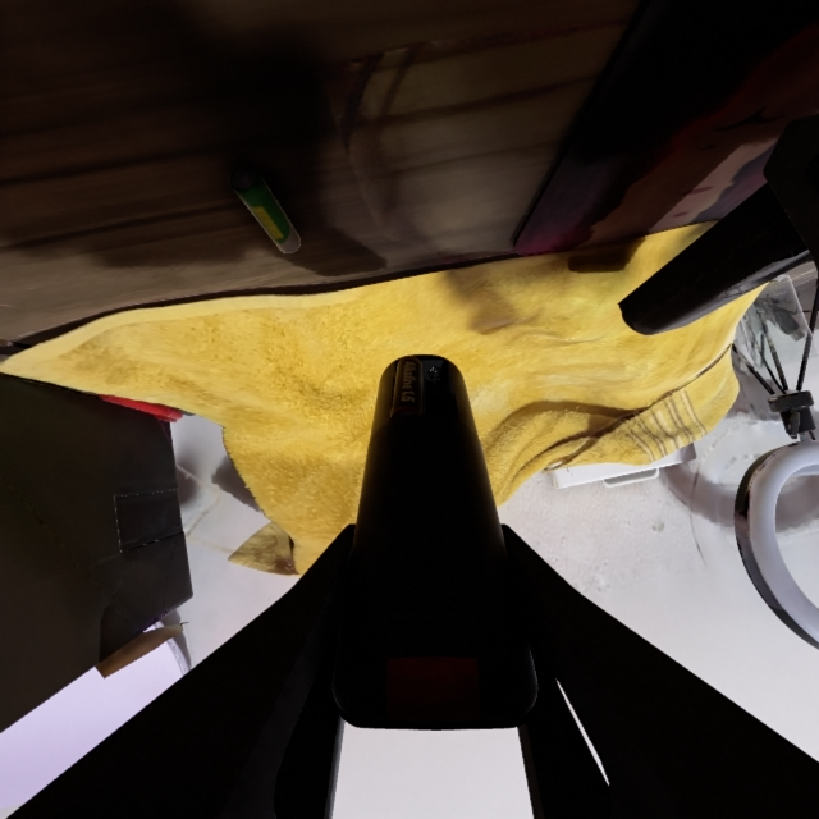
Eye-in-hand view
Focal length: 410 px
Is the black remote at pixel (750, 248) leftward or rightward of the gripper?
Right for the black remote at pixel (750, 248).
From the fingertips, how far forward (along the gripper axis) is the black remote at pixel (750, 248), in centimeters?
About 7.8 centimeters.
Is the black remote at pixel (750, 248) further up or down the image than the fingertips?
The black remote at pixel (750, 248) is further up in the image.
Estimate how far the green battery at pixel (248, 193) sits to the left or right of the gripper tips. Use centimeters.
That's 5.9 centimeters left.
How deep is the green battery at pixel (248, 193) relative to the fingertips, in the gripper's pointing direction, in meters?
0.073 meters forward.
